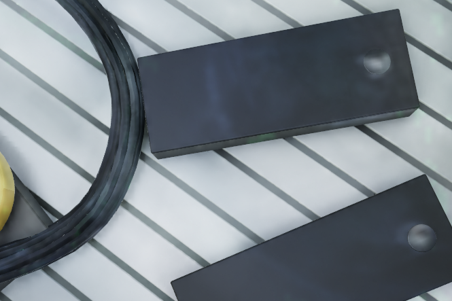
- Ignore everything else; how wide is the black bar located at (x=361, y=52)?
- 6.0 cm.
